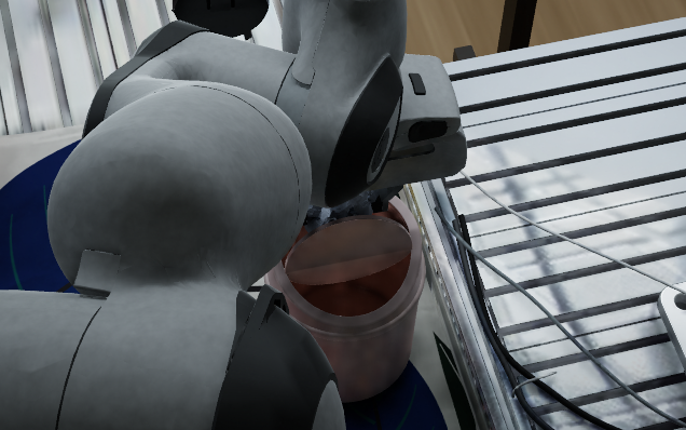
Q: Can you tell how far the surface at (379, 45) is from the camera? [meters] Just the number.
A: 1.03
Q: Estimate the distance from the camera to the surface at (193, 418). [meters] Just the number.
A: 0.63
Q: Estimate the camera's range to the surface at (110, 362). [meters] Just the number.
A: 0.64
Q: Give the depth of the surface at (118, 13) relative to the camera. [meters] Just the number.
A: 1.63
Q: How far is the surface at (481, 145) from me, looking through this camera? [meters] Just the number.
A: 1.46
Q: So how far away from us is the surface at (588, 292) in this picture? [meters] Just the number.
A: 1.36
